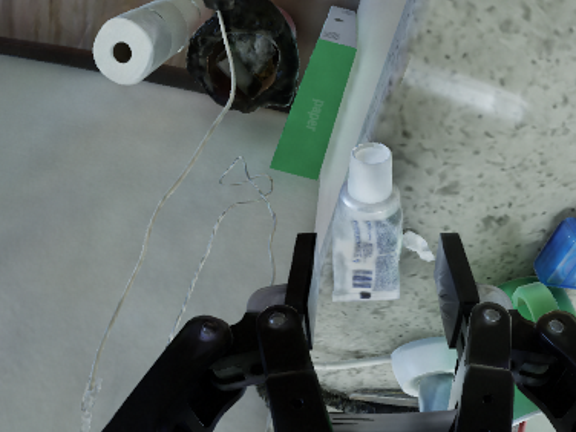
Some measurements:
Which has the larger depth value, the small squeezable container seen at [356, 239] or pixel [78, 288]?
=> I think pixel [78, 288].
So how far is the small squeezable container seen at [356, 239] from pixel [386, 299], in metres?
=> They're about 0.059 metres apart.
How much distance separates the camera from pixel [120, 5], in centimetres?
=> 93.4 centimetres or so.
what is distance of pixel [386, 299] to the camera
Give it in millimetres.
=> Roughly 221 millimetres from the viewpoint.
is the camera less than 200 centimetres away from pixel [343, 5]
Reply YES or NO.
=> YES
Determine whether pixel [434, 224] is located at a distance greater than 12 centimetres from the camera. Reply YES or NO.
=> YES
